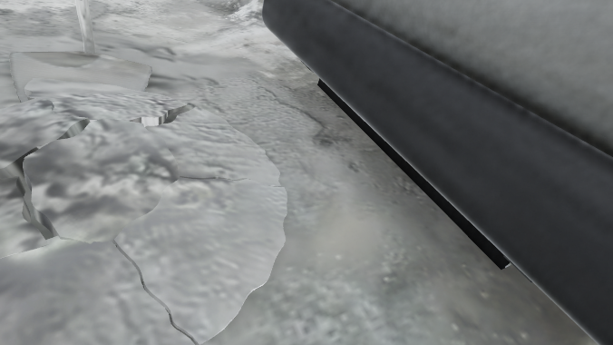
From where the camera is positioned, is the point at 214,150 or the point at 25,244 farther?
the point at 214,150

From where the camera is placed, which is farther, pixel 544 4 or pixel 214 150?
pixel 214 150

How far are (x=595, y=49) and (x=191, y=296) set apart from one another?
21.2 centimetres

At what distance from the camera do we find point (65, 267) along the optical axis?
133mm

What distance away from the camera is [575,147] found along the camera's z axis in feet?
0.438

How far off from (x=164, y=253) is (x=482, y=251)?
0.778 feet

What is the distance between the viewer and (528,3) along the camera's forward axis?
0.135 metres

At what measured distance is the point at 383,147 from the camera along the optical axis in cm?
32.0

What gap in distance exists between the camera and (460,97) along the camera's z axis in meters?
0.169

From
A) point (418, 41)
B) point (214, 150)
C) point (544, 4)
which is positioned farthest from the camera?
point (214, 150)

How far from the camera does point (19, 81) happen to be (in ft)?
0.751

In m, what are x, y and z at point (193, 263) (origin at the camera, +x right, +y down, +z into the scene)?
(-0.061, 0.049, 0.156)

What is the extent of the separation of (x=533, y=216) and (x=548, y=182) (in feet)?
0.058

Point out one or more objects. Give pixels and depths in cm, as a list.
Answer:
- hand trowel (92, 64): 28.4 cm

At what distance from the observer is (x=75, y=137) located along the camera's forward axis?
177mm

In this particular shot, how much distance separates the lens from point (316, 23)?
0.905 feet

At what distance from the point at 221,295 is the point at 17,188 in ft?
0.407

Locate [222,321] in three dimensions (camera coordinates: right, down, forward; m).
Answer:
(-0.041, 0.073, 0.142)
